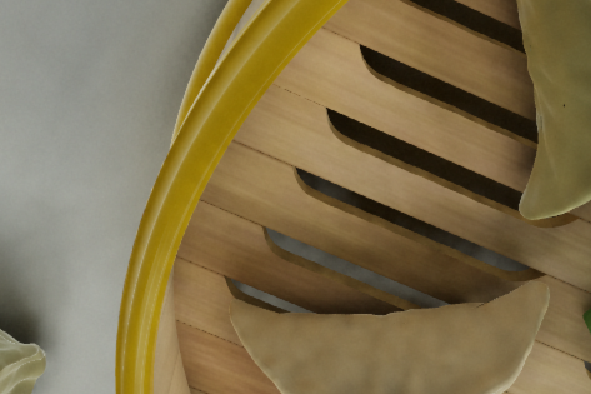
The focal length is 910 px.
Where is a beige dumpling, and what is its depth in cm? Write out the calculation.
Pixel: (336, 369)
Edge pixels: (266, 376), (524, 360)
Span in pixels = √((524 - 266)² + (376 - 360)²) = 258 px
True span ≈ 4.6 cm
Distance = focal length × true span / span in pixels = 910 × 4.6 / 258 = 16.2 cm
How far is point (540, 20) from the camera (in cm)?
14.5
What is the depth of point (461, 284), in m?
0.180
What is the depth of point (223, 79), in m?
0.129
